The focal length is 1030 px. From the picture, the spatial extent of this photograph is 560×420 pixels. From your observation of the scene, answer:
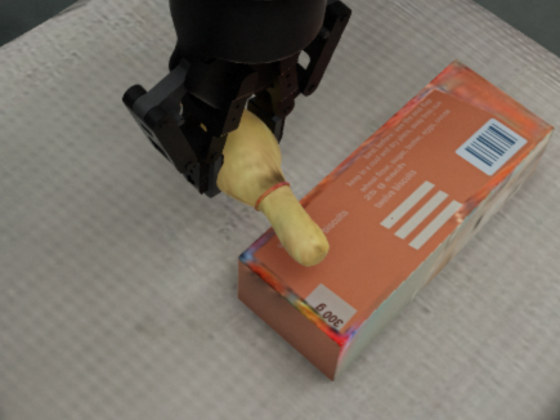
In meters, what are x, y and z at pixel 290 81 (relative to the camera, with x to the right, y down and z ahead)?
(0.005, -0.068, 0.541)

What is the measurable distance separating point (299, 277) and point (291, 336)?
1.81 inches

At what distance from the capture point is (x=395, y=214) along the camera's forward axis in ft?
2.10

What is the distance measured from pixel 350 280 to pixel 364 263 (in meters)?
0.01

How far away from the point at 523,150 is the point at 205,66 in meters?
0.27

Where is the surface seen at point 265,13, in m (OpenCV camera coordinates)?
(-0.006, -0.086, 0.449)

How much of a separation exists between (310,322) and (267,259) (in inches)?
1.88

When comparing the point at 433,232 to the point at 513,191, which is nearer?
the point at 433,232

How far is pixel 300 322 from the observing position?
61.2 centimetres

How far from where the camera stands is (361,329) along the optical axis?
0.60 meters

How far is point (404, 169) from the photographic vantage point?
0.66 metres

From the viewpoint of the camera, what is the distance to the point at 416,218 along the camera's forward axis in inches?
25.13

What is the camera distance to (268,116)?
0.58 meters

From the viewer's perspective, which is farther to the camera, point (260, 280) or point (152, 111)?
point (260, 280)

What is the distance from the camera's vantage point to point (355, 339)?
60.9 cm

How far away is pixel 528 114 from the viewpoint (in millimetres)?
686
